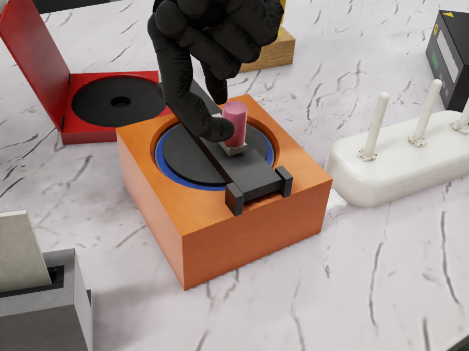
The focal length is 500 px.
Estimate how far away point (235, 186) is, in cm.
42.1
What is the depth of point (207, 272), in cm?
45.6
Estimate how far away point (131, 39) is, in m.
0.81
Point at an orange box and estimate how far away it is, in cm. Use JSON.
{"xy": [184, 219], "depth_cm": 41.8}
